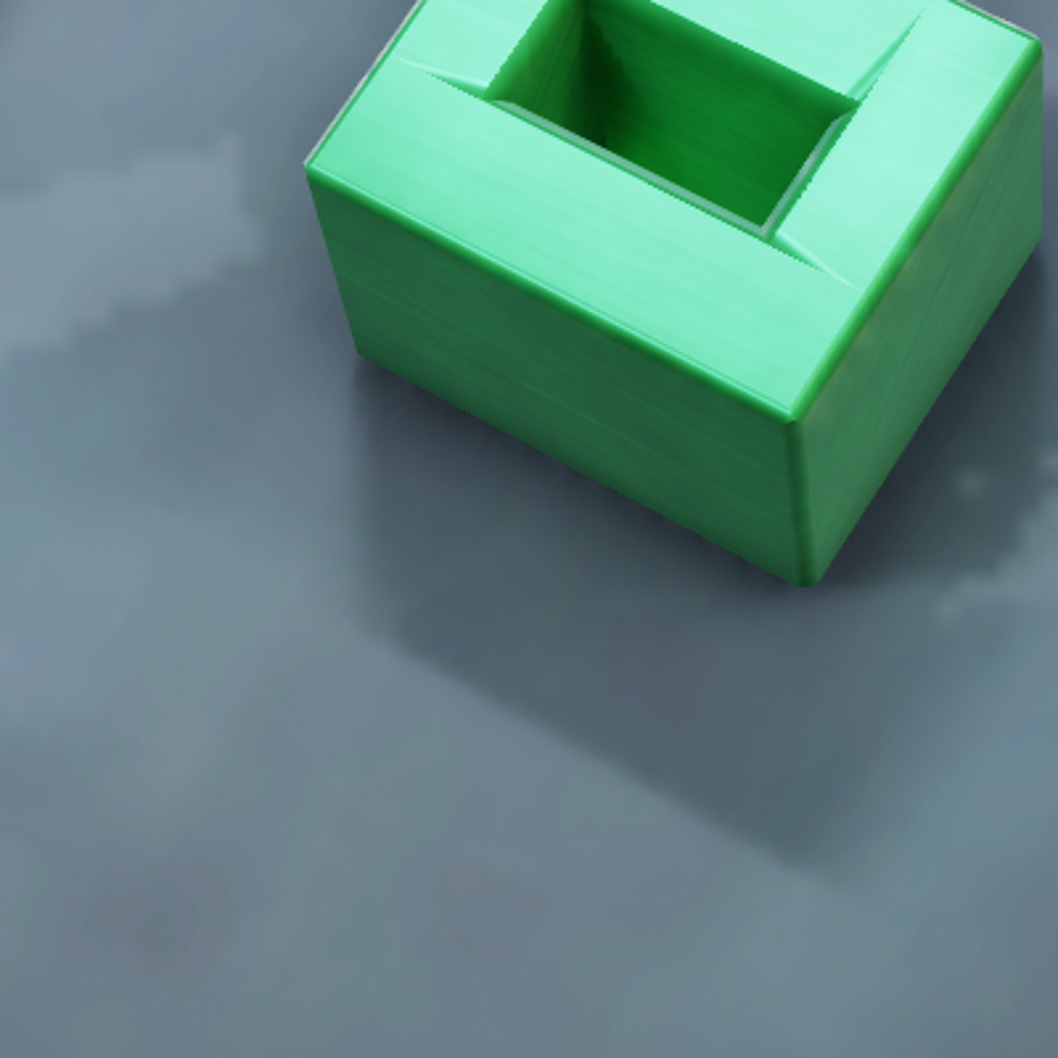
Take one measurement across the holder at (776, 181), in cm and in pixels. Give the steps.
Actual size ≈ 6.2 cm
Opposite edges: (394, 34), (972, 341)
Size in pixels = √((972 − 394)² + (341 − 34)²) = 654 px
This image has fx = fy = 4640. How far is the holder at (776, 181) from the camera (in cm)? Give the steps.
Distance from the camera = focal length × actual size / size in pixels = 4640 × 6.2 / 654 = 44.0 cm
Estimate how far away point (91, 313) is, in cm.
45.6
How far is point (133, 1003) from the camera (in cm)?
42.6
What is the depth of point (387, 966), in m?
0.424
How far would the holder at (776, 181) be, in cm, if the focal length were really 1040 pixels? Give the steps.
Distance from the camera = focal length × actual size / size in pixels = 1040 × 6.2 / 654 = 9.9 cm
